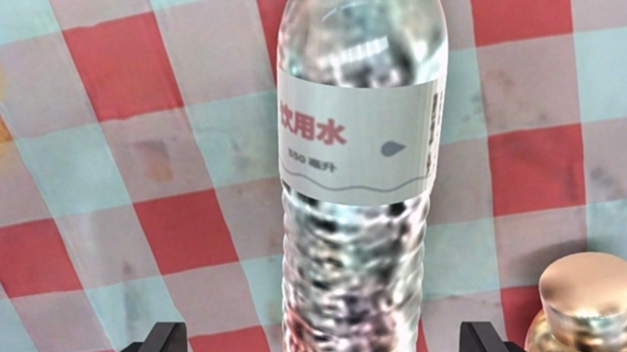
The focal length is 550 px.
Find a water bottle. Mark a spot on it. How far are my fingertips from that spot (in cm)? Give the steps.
Where the fingertips would meet: pixel (323, 351), depth ≈ 14.7 cm
Water bottle: pixel (347, 182), depth ≈ 17.6 cm
Forward = object depth − fingertip depth = 17.6 − 14.7 = 2.9 cm
Right of the fingertips ≈ 0.8 cm
Down from the fingertips ≈ -4.3 cm
Total distance = √(forward² + right² + down²) = √(2.9² + 0.8² + (-4.3)²) = 5.2 cm
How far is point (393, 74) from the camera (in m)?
0.162
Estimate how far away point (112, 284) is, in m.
0.266
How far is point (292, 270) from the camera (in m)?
0.208
